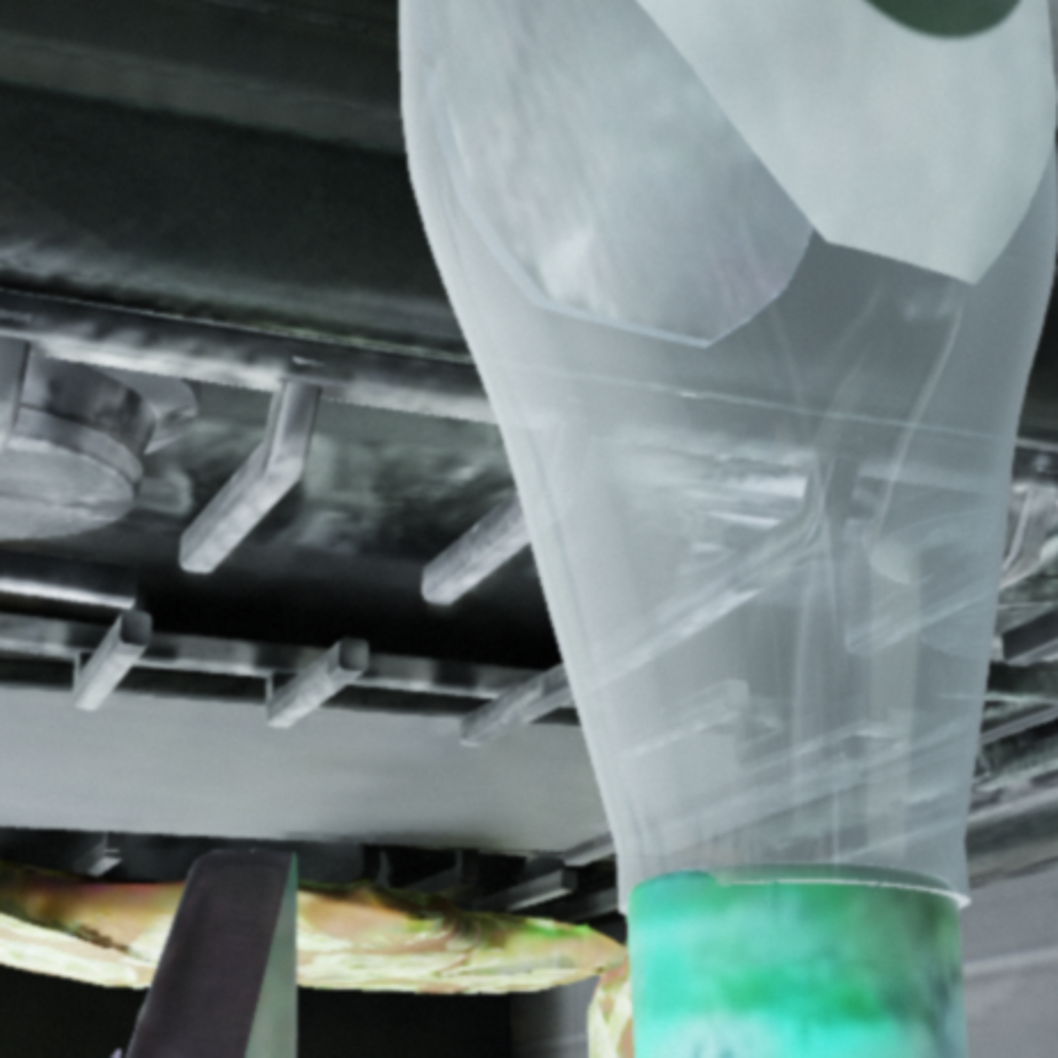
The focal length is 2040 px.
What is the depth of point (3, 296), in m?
0.377
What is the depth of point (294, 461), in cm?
39.7
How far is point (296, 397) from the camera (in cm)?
39.4
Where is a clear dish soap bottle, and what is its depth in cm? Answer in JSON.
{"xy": [640, 227], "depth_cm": 20.2}
